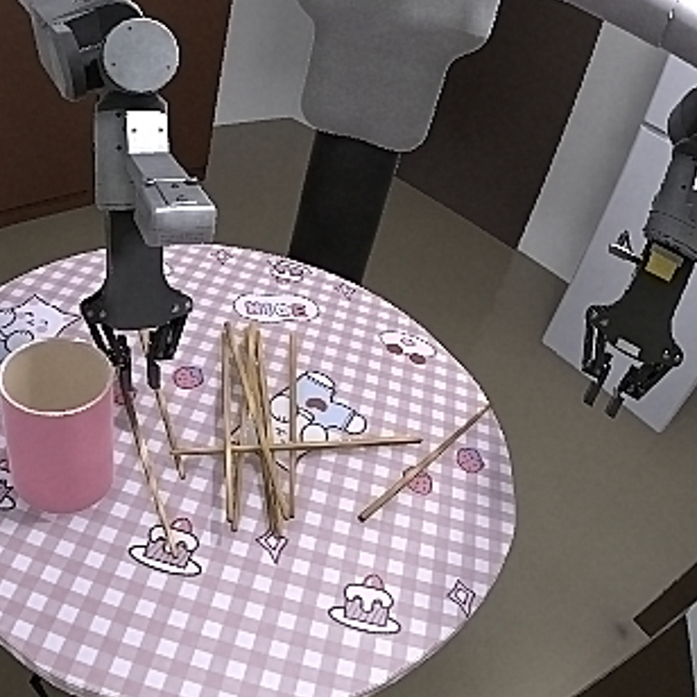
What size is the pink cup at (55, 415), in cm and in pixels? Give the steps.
Actual size ~ 13.5 cm
Endpoints: (54, 337), (58, 513)
Apparent size = sqrt((58 - 54)**2 + (513 - 337)**2) = 176 px
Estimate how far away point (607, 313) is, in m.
0.480
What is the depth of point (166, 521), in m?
0.500
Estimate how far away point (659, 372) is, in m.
0.476
